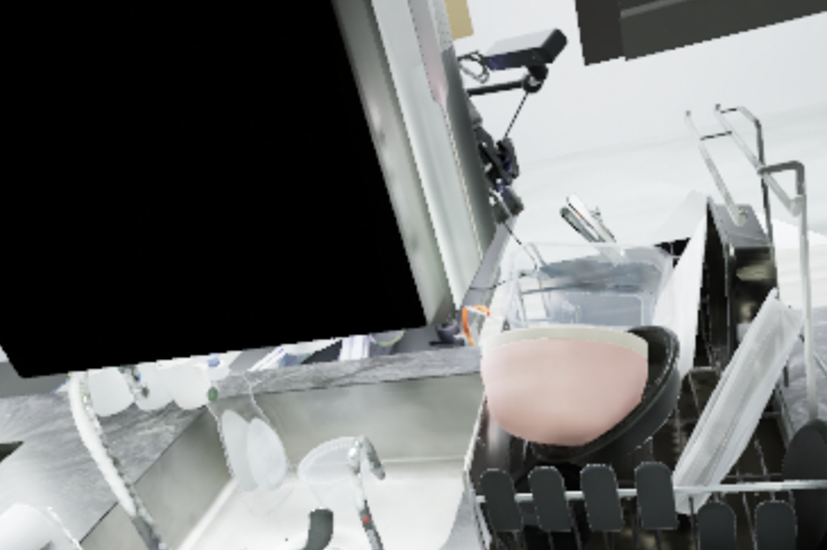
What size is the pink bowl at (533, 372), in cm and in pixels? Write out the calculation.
True size ~ 13.6 cm
Edges: (484, 391), (642, 391)
Apparent size = 642 - 484 = 158 px
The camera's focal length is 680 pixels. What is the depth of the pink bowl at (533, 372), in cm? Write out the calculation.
Depth = focal length * true size / apparent size = 680 * 13.6 / 158 = 58.5 cm
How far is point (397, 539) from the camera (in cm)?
97.4
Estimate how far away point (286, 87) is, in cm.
33.8
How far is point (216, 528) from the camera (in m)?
1.11
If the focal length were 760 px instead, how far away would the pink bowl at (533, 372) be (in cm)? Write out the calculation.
Depth = focal length * true size / apparent size = 760 * 13.6 / 158 = 65.4 cm
